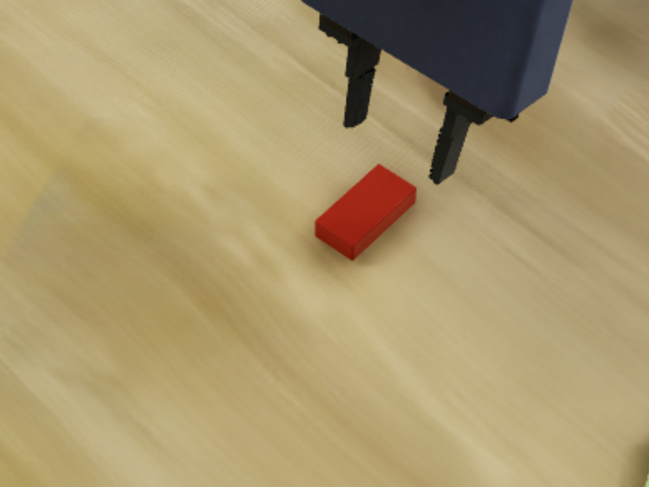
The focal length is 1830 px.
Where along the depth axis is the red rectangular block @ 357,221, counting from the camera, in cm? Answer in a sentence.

The distance between the lens and the red rectangular block @ 357,221 is 107.7 cm.

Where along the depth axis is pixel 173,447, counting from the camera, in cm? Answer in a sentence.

The distance between the lens and pixel 173,447 is 99.7 cm.

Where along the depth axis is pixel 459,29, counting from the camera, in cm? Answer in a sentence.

The distance between the lens and pixel 459,29 is 96.6 cm.

